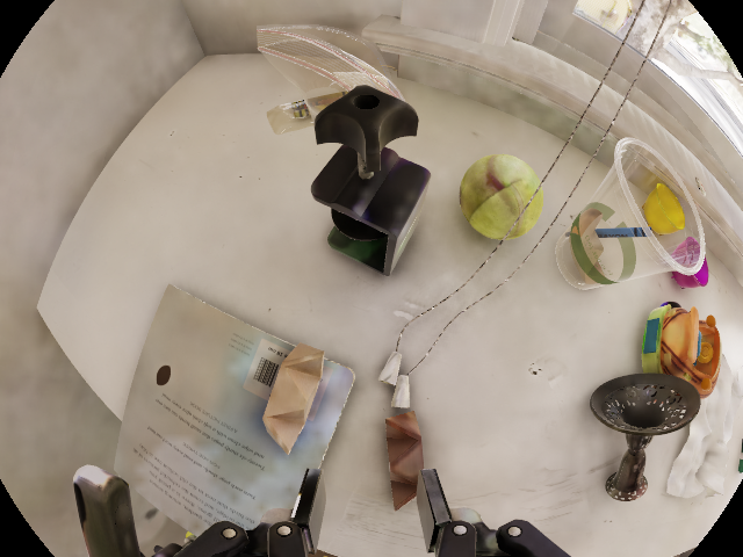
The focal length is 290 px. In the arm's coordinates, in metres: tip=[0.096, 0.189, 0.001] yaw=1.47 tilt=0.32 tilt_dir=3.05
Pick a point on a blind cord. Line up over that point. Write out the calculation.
Blind cord: at (397, 399)
Going straight down, the gripper lands at: (372, 449)
Gap right in the image ≈ 0.016 m
Gap up in the image ≈ 0.037 m
Image right, in the arm's axes = (cos(yaw), sin(yaw)) = (cos(1.47), sin(1.47)) = (0.101, 0.995)
Image up, in the arm's axes = (-sin(yaw), cos(yaw)) = (-0.995, 0.101)
Move = gap right · image right + gap up · image up = 0.016 · (0.101, 0.995) + 0.037 · (-0.995, 0.101) = (-0.035, 0.020) m
Goal = tip + move = (0.096, 0.189) + (-0.035, 0.020) = (0.061, 0.209) m
Length of the move = √((-0.035)² + 0.020²) = 0.040 m
Already lined up (within 0.02 m)? 0.040 ≥ 0.02, so no
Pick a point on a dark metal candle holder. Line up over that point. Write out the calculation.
Dark metal candle holder: at (642, 426)
Going straight down, the gripper lands at: (372, 449)
Gap right in the image ≈ 0.214 m
Gap up in the image ≈ -0.013 m, ignoring height (the point only appears above the landing spot because of the viewpoint)
Image right, in the arm's axes = (cos(yaw), sin(yaw)) = (cos(1.47), sin(1.47)) = (0.101, 0.995)
Image up, in the arm's axes = (-sin(yaw), cos(yaw)) = (-0.995, 0.101)
Move = gap right · image right + gap up · image up = 0.214 · (0.101, 0.995) + (-0.013) · (-0.995, 0.101) = (0.035, 0.212) m
Goal = tip + move = (0.096, 0.189) + (0.035, 0.212) = (0.131, 0.401) m
Length of the move = √(0.035² + 0.212²) = 0.215 m
Already lined up (within 0.02 m)? 0.215 ≥ 0.02, so no
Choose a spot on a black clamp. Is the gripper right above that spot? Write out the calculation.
Black clamp: at (360, 200)
Going straight down, the gripper lands at: (372, 449)
Gap right in the image ≈ -0.006 m
Gap up in the image ≈ 0.137 m
Image right, in the arm's axes = (cos(yaw), sin(yaw)) = (cos(1.47), sin(1.47)) = (0.101, 0.995)
Image up, in the arm's axes = (-sin(yaw), cos(yaw)) = (-0.995, 0.101)
Move = gap right · image right + gap up · image up = -0.006 · (0.101, 0.995) + 0.137 · (-0.995, 0.101) = (-0.137, 0.008) m
Goal = tip + move = (0.096, 0.189) + (-0.137, 0.008) = (-0.041, 0.197) m
Length of the move = √((-0.137)² + 0.008²) = 0.137 m
Lined up (within 0.02 m)? 0.137 ≥ 0.02, so no
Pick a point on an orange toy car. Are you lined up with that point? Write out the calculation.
Orange toy car: at (670, 351)
Going straight down, the gripper lands at: (372, 449)
Gap right in the image ≈ 0.247 m
Gap up in the image ≈ 0.043 m
Image right, in the arm's axes = (cos(yaw), sin(yaw)) = (cos(1.47), sin(1.47)) = (0.101, 0.995)
Image up, in the arm's axes = (-sin(yaw), cos(yaw)) = (-0.995, 0.101)
Move = gap right · image right + gap up · image up = 0.247 · (0.101, 0.995) + 0.043 · (-0.995, 0.101) = (-0.018, 0.250) m
Goal = tip + move = (0.096, 0.189) + (-0.018, 0.250) = (0.078, 0.439) m
Length of the move = √((-0.018)² + 0.250²) = 0.251 m
Lined up (within 0.02 m)? 0.251 ≥ 0.02, so no
